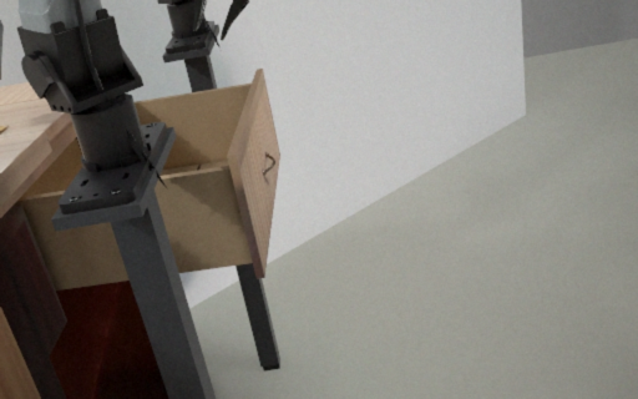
estimated depth of the point at (253, 156) ... 0.945 metres.
lens-to-point at (142, 120) distance ... 1.198 metres.
the point at (72, 279)/the point at (105, 114) closer to camera ... The point at (105, 114).
sensor-to-point at (45, 121) distance ... 0.891 metres.
